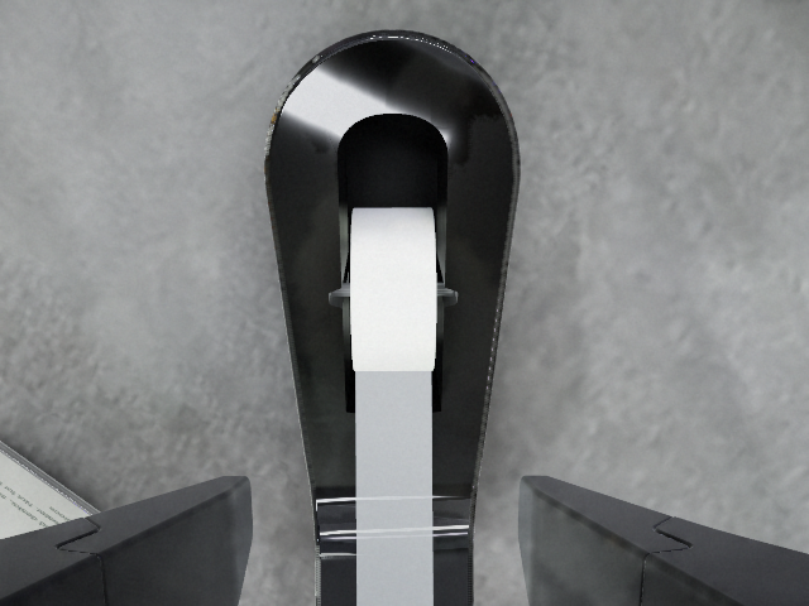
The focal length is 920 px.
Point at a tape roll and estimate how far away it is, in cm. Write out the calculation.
Location: (384, 263)
Edge pixels: (393, 208), (393, 371)
Size in the image = 371 - 208 = 163 px
True size ≈ 3.9 cm
Distance from the camera = focal length · true size / size in the image = 920 · 3.9 / 163 = 22.0 cm
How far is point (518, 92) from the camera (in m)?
0.261
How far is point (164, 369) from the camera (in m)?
0.282
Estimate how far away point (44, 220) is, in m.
0.268
